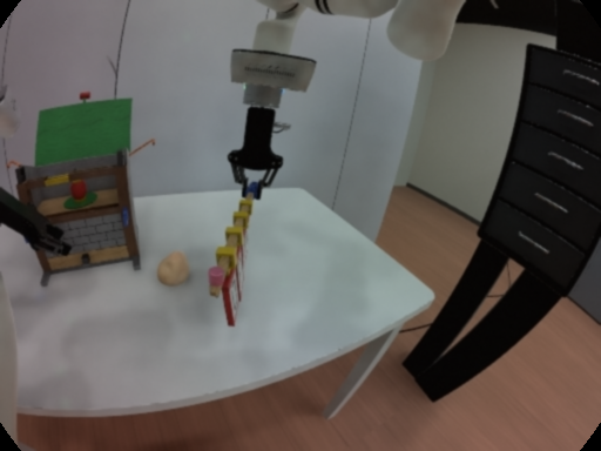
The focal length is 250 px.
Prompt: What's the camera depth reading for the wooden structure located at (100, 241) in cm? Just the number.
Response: 33.4

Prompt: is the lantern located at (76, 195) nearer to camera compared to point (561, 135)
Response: yep

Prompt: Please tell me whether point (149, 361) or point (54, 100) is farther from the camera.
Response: point (54, 100)

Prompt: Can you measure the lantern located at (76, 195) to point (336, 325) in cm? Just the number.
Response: 49.3

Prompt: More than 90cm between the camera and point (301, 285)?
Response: nope

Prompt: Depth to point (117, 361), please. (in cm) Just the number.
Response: 21.9

